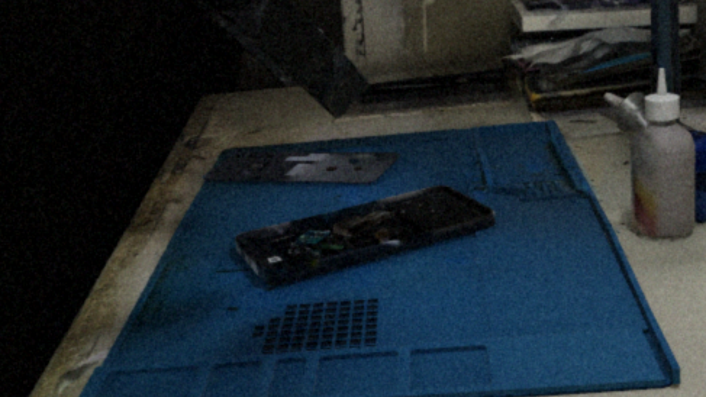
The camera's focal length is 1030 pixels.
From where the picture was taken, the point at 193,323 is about 59.1 centimetres away.
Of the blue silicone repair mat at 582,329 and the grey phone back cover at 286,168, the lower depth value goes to the blue silicone repair mat.
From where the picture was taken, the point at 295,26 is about 50.1 centimetres away.
